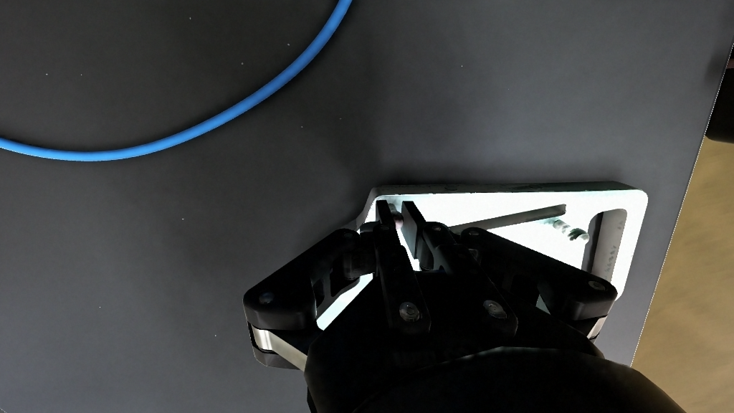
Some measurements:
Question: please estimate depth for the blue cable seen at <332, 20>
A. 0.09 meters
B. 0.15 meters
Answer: B. 0.15 meters

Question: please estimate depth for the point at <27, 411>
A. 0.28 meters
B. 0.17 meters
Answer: A. 0.28 meters

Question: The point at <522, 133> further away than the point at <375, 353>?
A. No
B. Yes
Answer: B. Yes

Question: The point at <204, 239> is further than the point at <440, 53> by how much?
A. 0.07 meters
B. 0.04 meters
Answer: B. 0.04 meters

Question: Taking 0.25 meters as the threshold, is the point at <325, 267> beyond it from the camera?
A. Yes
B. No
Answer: B. No

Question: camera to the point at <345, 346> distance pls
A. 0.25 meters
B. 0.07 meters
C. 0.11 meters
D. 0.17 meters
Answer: B. 0.07 meters

